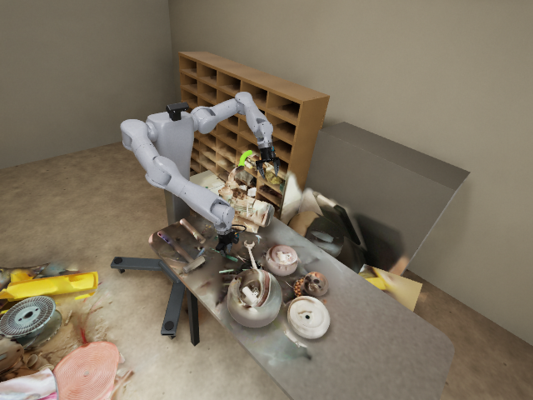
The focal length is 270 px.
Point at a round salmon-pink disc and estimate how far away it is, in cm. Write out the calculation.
Pixel: (74, 381)
Opposite edges: (51, 370), (116, 370)
Size in pixels = 116 - 51 = 65 px
Physical size ~ 32.4 cm
Distance from the camera = focal length * physical size / size in pixels = 270 * 32.4 / 65 = 134.6 cm
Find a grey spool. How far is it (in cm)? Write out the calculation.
Pixel: (28, 329)
Opposite edges: (19, 302), (40, 344)
Size in pixels = sqrt((40 - 19)**2 + (344 - 302)**2) = 47 px
Physical size ~ 29.3 cm
Distance from the camera = focal length * physical size / size in pixels = 270 * 29.3 / 47 = 168.3 cm
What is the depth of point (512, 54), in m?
1.547
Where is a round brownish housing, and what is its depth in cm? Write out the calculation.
Pixel: (275, 262)
Opposite edges: (265, 260), (297, 260)
Size in pixels = 297 - 265 = 32 px
Physical size ~ 15.4 cm
Distance from the camera = focal length * physical size / size in pixels = 270 * 15.4 / 32 = 129.9 cm
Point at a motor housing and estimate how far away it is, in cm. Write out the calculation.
Pixel: (259, 297)
Opposite edges: (254, 269), (254, 327)
Size in pixels = 327 - 269 = 58 px
Physical size ~ 22.6 cm
Distance from the camera = focal length * physical size / size in pixels = 270 * 22.6 / 58 = 105.2 cm
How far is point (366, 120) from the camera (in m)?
2.250
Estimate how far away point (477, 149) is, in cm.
182.0
